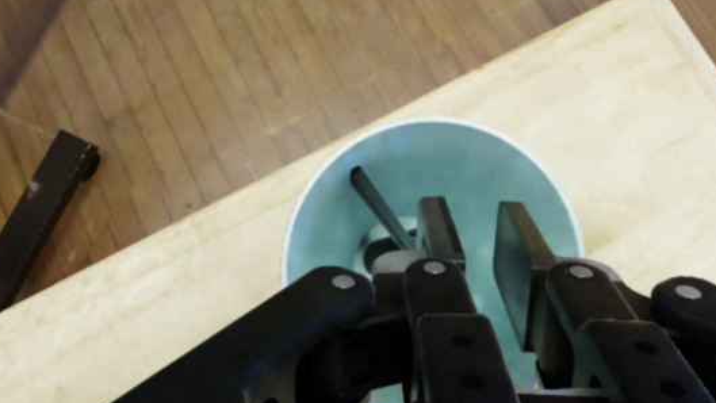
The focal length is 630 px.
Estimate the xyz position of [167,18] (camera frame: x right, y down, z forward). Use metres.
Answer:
(-0.397, -0.382, 1.273)

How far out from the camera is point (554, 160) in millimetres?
320

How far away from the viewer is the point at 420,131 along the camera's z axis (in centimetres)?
20.1

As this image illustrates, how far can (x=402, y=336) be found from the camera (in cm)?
12.2

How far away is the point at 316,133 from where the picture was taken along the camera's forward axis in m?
1.240

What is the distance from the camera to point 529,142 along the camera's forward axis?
12.66 inches

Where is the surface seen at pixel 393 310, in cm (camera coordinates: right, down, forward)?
(0.7, 2.0, 12.2)

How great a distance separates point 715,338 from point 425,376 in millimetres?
56

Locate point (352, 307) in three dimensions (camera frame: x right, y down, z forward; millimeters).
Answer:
(-1, 19, 115)

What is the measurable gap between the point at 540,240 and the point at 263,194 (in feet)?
0.651

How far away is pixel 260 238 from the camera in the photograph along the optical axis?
0.317 meters

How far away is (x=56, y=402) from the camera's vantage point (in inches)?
12.20

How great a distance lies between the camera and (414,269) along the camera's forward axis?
0.126 m

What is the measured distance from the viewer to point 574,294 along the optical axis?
11.9 centimetres
